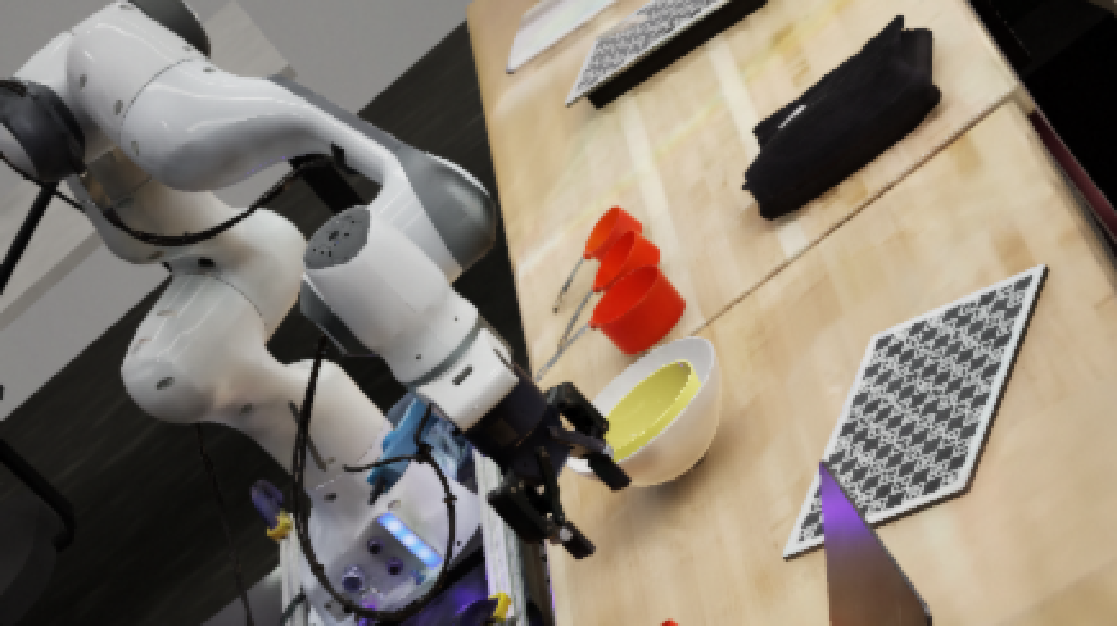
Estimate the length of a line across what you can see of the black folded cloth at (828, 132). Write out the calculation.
Real span: about 24.0 cm
Edges: (750, 193), (931, 53)
Apparent span = sqrt((931 - 750)^2 + (193 - 53)^2) = 229 px
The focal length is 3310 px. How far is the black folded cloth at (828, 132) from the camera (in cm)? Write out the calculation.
Distance from the camera = focal length * real span / apparent span = 3310 * 24.0 / 229 = 346.9 cm
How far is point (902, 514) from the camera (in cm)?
274.4
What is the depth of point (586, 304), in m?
3.565
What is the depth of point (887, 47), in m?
3.427
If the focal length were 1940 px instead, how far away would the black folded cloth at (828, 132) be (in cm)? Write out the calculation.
Distance from the camera = focal length * real span / apparent span = 1940 * 24.0 / 229 = 203.3 cm
